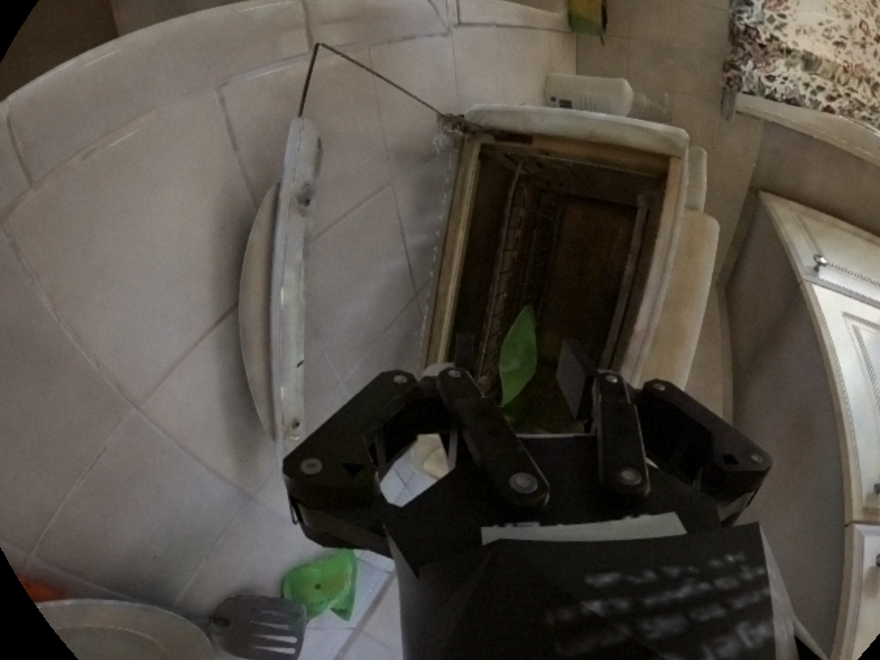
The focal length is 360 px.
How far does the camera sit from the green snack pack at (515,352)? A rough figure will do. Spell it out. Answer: Thirty-five centimetres
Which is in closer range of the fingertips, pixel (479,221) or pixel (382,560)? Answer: Pixel (479,221)
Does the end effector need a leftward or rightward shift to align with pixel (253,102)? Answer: Left
